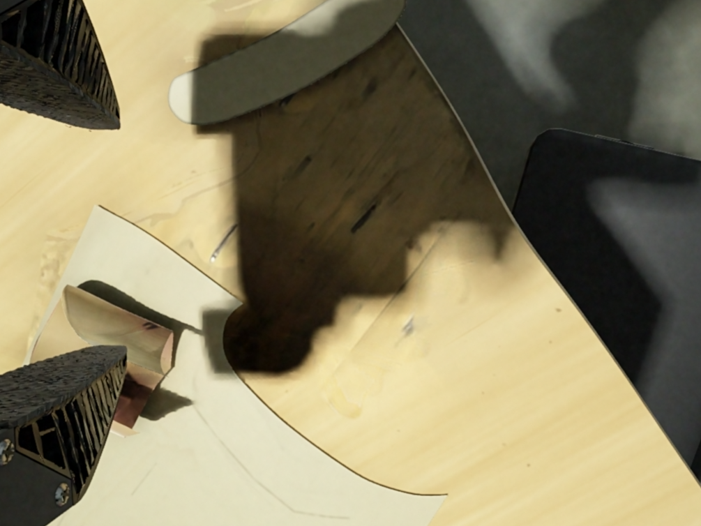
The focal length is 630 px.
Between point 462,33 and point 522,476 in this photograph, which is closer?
point 522,476

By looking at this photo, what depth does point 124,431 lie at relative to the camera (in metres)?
0.216

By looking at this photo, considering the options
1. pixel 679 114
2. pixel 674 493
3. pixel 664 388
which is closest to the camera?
pixel 674 493

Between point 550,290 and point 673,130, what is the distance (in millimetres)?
825

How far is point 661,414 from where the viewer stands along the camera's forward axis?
661mm

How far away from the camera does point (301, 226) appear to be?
0.231 metres

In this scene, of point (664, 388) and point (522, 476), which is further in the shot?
point (664, 388)

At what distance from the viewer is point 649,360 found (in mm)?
659

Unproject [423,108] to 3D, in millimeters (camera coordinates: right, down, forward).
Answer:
(25, -53, 218)

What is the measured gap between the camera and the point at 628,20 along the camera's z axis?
91.1cm

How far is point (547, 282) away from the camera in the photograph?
21.4 centimetres

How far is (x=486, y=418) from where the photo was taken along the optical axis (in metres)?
0.223

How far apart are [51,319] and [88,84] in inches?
5.17

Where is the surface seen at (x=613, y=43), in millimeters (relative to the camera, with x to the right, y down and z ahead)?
(380, -316, 917)

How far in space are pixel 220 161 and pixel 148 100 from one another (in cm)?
3.6

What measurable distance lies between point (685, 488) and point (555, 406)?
5.1 cm

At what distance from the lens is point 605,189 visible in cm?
65.3
